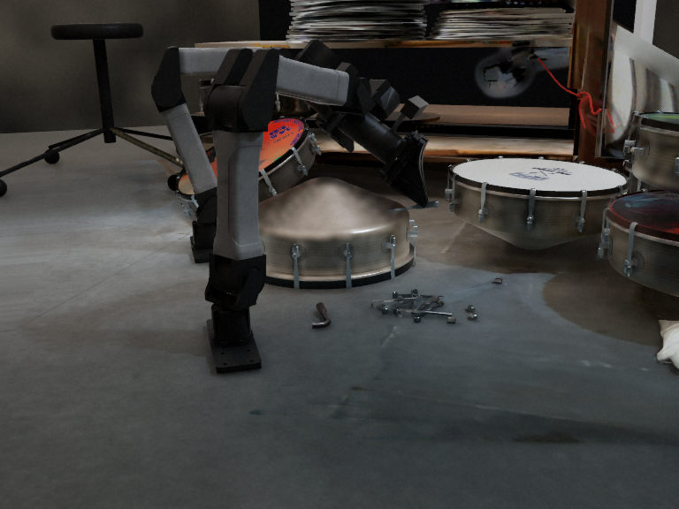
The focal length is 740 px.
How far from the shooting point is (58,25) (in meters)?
2.382

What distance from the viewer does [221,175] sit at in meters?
1.122

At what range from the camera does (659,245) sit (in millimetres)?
1188

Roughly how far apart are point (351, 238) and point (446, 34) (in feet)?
2.620

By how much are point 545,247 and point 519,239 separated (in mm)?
118

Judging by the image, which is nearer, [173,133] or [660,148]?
[660,148]

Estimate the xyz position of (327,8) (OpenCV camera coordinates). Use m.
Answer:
(-0.033, -0.673, 2.017)

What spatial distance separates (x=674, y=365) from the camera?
42.51 inches

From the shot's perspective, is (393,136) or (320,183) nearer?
(393,136)

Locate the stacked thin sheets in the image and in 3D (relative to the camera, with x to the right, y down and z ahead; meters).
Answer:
[391,25], at (0.141, -0.624, 2.008)

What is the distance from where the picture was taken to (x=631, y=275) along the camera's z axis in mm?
1250

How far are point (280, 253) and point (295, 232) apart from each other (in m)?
0.054

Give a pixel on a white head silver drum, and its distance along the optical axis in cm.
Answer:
(536, 208), 148.6 cm

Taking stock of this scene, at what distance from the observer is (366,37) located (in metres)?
2.014

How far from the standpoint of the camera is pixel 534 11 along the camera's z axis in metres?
1.863

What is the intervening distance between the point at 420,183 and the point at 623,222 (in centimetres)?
35.2

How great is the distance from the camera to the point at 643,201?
136.8 centimetres

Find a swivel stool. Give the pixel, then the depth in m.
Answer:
(85, 33), 2.349 m

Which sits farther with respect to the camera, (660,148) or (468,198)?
(468,198)

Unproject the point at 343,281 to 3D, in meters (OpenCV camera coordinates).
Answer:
(0.008, 0.053, 1.448)
